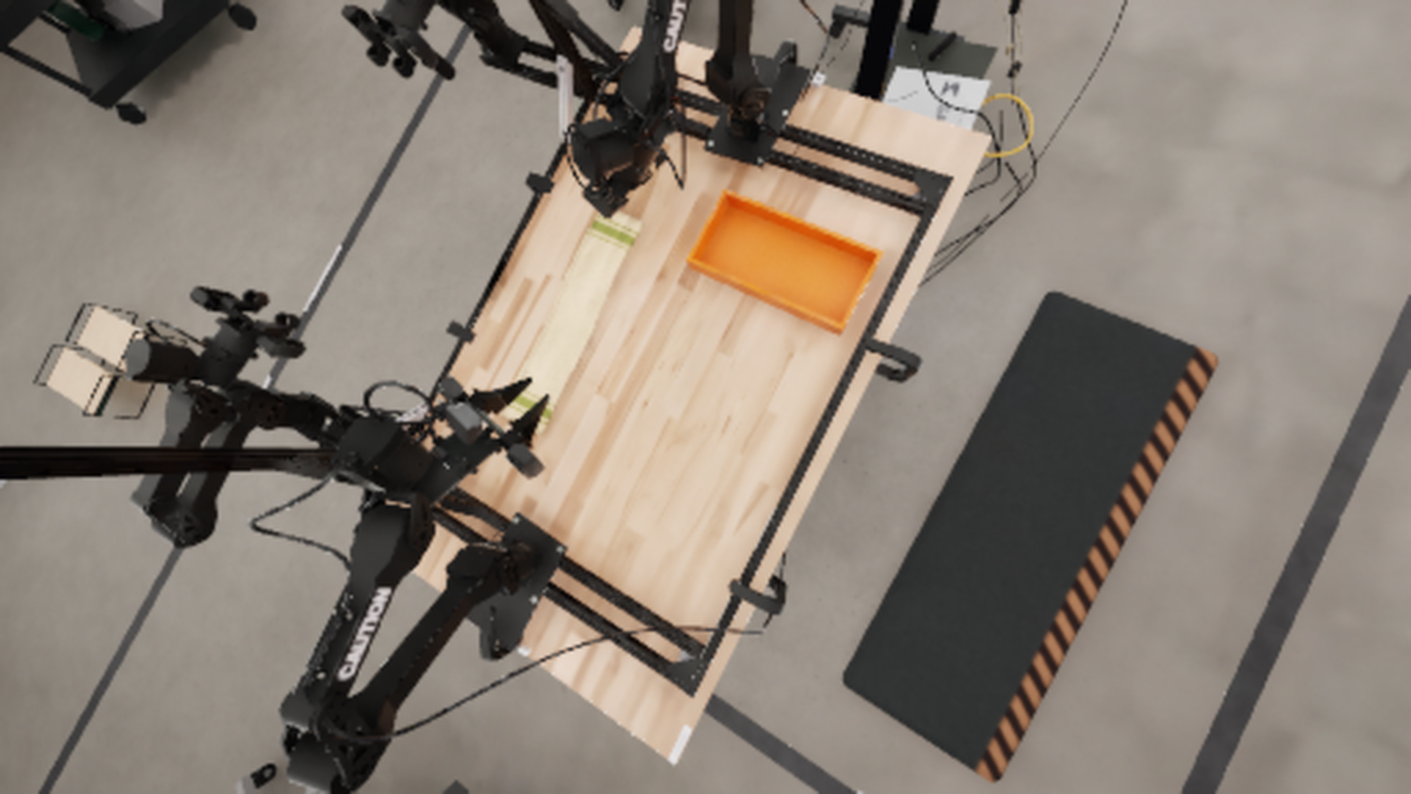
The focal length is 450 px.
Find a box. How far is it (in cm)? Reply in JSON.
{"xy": [742, 260], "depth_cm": 85.1}
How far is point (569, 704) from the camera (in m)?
1.641
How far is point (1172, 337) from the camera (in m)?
1.420
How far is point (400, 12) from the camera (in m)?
0.802
